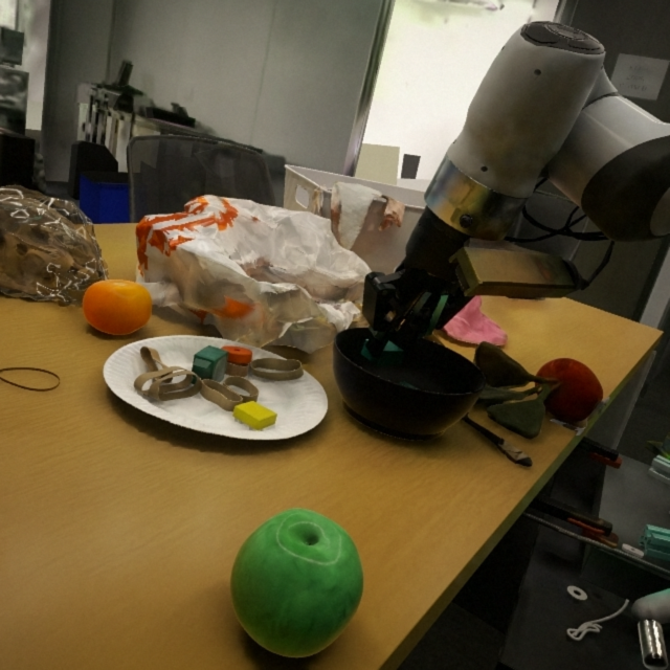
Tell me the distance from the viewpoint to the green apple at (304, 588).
Roughly 13.8 inches.
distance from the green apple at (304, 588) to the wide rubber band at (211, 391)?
Roughly 12.7 inches.
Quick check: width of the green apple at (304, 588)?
Roughly 3.1 inches.
